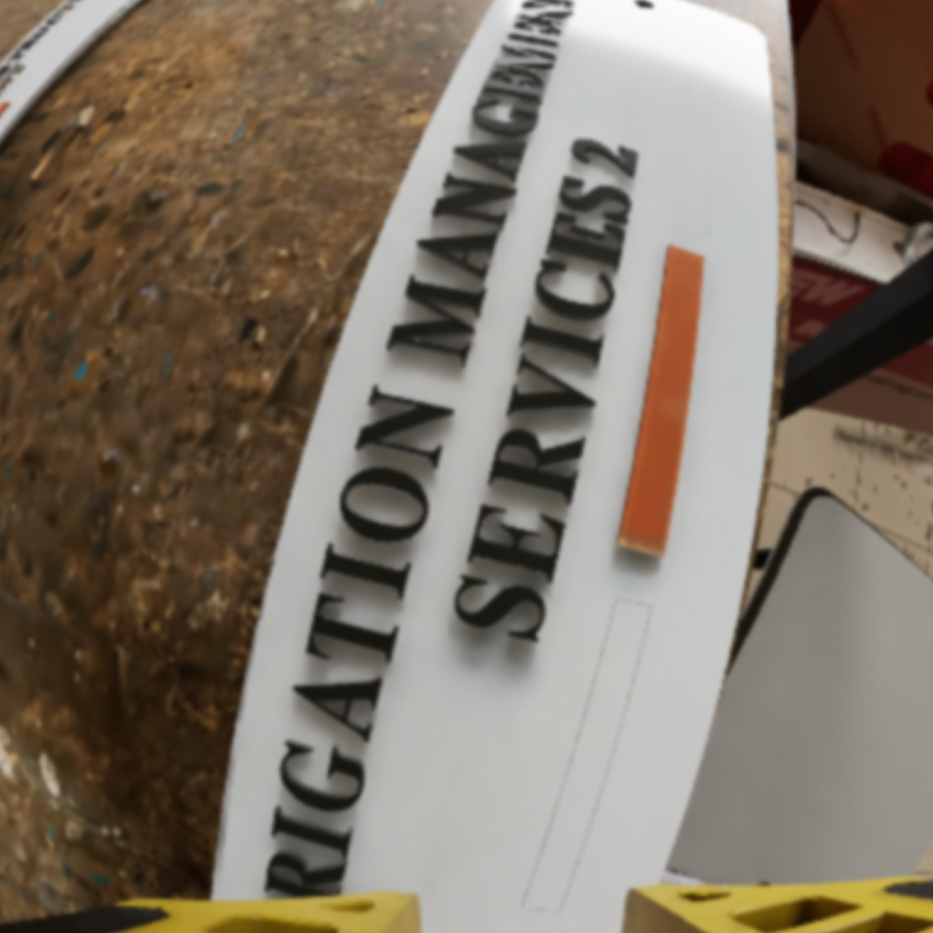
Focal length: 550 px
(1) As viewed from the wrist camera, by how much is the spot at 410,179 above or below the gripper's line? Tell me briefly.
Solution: Approximately 175 millimeters up.
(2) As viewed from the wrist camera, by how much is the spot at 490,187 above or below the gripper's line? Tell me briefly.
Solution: Approximately 169 millimeters up.
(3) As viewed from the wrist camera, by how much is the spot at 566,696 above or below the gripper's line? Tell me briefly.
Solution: Approximately 15 millimeters up.
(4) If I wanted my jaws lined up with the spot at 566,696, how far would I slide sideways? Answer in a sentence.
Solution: It comes to 16 millimeters to the right.
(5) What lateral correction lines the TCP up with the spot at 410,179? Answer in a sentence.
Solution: I'd say 31 millimeters to the left.
